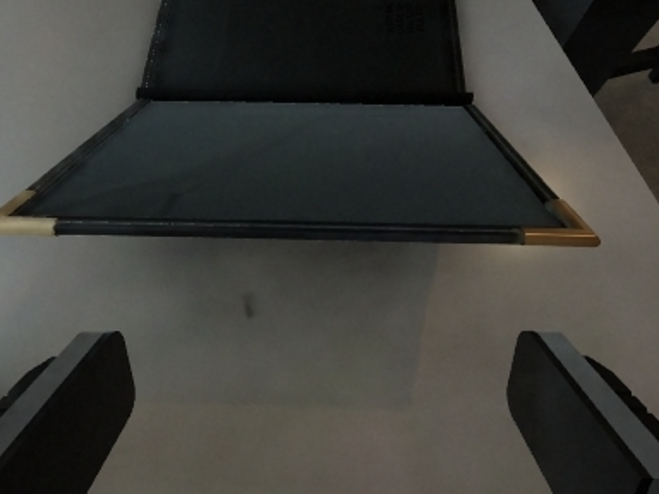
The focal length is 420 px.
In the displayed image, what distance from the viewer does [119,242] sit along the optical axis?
24.6 cm

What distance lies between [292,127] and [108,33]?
18.3cm

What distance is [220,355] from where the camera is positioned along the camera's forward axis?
0.729 feet

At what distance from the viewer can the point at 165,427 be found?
8.22 inches

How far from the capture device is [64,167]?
0.184m

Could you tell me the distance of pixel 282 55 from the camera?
0.291 meters

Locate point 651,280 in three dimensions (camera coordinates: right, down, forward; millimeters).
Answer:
(183, 19, 242)

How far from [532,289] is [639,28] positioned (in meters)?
0.570

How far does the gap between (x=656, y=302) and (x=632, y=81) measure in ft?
4.409

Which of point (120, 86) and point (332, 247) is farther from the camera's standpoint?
point (120, 86)

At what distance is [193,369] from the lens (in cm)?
21.9

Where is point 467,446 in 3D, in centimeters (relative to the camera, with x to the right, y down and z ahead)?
(6.8, 9.8, 20.8)

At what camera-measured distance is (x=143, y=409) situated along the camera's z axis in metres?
0.212

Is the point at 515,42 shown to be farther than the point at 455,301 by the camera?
Yes

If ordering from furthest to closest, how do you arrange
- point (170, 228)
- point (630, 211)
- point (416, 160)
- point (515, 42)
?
1. point (515, 42)
2. point (630, 211)
3. point (416, 160)
4. point (170, 228)

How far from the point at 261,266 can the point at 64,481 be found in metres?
0.173

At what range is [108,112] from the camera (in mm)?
280
